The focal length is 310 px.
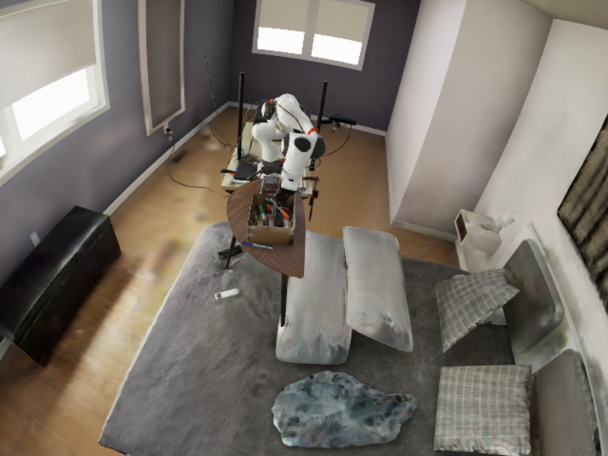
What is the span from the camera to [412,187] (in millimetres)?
2801

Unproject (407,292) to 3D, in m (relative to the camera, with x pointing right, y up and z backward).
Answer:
(0.657, -0.409, -1.880)

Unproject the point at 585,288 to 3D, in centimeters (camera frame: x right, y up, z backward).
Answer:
(149.2, -32.0, -114.5)

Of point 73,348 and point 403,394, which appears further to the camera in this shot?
point 73,348

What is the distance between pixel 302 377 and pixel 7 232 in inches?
85.03

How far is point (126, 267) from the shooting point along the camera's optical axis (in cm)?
226.9

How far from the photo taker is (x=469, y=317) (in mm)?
1382

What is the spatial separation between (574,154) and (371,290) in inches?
61.30

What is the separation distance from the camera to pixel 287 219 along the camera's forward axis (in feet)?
4.526

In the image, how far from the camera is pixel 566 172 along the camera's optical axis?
1454 mm

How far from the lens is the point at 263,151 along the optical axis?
6.240ft

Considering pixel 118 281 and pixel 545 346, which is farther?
pixel 118 281

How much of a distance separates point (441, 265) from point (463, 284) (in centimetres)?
56.3

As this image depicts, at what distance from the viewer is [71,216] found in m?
2.005

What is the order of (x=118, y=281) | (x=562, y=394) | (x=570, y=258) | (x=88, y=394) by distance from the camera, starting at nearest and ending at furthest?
1. (x=562, y=394)
2. (x=570, y=258)
3. (x=88, y=394)
4. (x=118, y=281)

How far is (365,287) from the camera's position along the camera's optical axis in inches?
60.24

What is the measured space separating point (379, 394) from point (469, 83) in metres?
2.313
